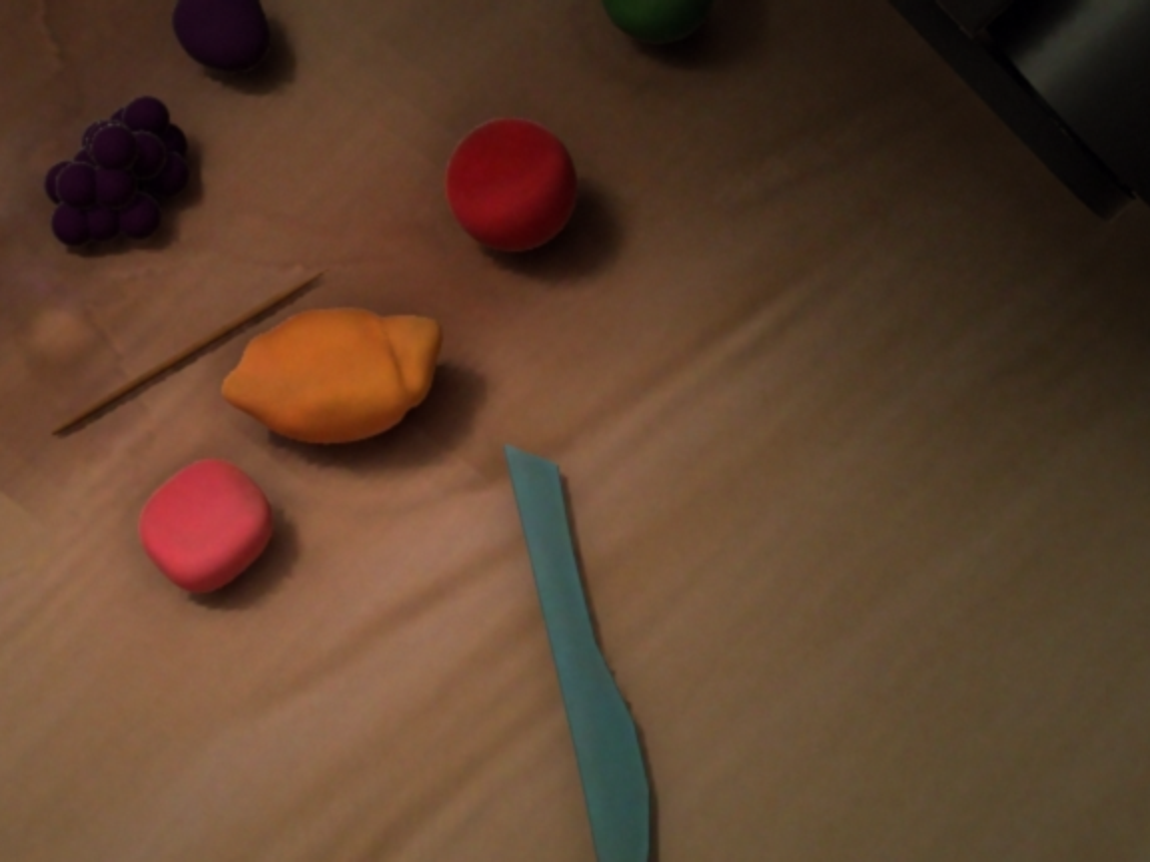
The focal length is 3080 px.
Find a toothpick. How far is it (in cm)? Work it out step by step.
Location: (258, 312)
Endpoints: (52, 433), (329, 268)
Apparent size = √((329 − 52)² + (433 − 268)²) = 322 px
Real size ≈ 7.4 cm
Depth = focal length × real size ÷ apparent size = 3080 × 7.4 ÷ 322 = 70.8 cm
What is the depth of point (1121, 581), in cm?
67.0
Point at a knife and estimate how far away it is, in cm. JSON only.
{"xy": [605, 721], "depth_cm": 64.9}
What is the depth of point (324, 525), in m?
0.673
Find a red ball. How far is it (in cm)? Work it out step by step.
Location: (516, 158)
Endpoints: (511, 118), (511, 250)
Apparent size = 250 − 118 = 132 px
Real size ≈ 3.0 cm
Depth = focal length × real size ÷ apparent size = 3080 × 3.0 ÷ 132 = 70.0 cm
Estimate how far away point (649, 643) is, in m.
0.662
